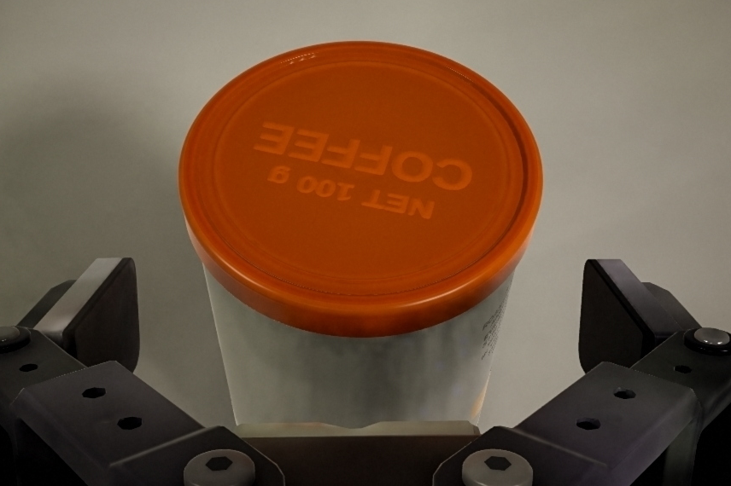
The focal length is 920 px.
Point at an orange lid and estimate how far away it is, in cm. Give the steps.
Location: (354, 209)
Opposite edges: (178, 189), (542, 189)
Apparent size = 542 - 178 = 364 px
Real size ≈ 7.3 cm
Distance = focal length × real size / apparent size = 920 × 7.3 / 364 = 18.5 cm
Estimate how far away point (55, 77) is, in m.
0.399
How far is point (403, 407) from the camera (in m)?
0.203
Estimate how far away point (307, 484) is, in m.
0.098
